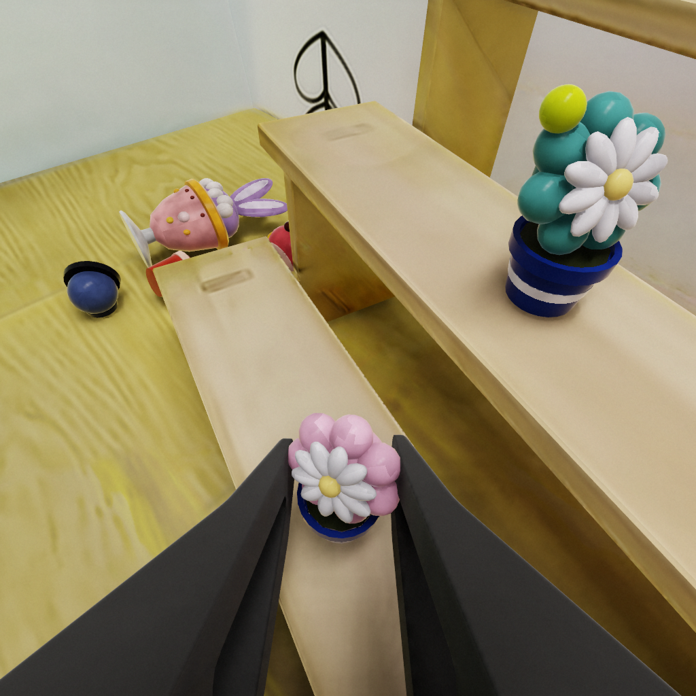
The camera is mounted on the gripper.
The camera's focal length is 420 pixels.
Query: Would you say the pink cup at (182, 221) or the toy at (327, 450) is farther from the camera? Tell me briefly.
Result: I'd go with the pink cup.
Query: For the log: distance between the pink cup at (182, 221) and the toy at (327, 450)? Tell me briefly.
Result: ~22.3 cm
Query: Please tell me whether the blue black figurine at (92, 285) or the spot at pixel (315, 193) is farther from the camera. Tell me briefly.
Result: The blue black figurine at (92, 285).
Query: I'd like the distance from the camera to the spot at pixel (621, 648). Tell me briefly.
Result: It's about 4.6 cm away.
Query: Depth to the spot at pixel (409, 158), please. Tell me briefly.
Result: The depth is 16.6 cm.
